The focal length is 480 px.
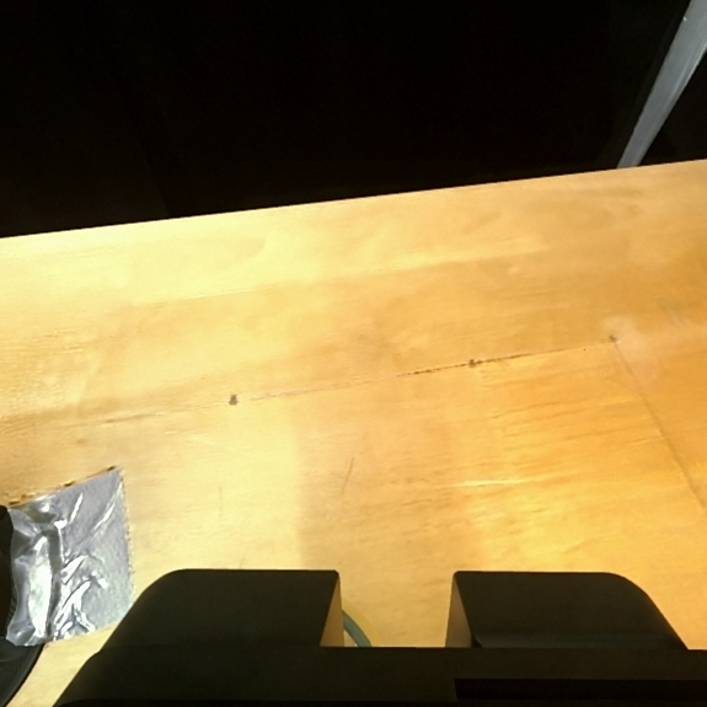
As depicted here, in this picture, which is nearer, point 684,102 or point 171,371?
point 171,371

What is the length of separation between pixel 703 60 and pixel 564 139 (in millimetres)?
181

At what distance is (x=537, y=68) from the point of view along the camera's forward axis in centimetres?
54.7

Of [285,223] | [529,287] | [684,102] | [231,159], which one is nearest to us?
[529,287]

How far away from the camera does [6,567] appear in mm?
216

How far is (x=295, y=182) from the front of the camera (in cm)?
65.3

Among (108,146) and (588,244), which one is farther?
(108,146)

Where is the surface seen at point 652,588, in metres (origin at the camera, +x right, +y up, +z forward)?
(0.135, -0.106, 0.203)

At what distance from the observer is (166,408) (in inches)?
10.53

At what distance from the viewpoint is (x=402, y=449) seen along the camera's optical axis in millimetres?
247

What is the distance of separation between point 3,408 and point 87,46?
33.9cm

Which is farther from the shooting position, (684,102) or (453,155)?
(453,155)

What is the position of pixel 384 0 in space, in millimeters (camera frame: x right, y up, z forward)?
(32, 337, 482)

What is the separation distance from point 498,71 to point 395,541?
554 mm

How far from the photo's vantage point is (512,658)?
3.7cm

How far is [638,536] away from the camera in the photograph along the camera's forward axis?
215 mm

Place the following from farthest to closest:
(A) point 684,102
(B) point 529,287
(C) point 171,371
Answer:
(A) point 684,102
(B) point 529,287
(C) point 171,371

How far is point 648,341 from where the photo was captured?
0.275 metres

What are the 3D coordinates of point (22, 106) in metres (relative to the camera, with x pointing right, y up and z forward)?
(-0.312, 0.233, 0.503)

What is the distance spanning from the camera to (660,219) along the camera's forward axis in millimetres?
330

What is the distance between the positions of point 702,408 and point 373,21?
0.466 m

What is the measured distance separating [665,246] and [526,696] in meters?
0.358

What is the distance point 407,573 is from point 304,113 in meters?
0.526
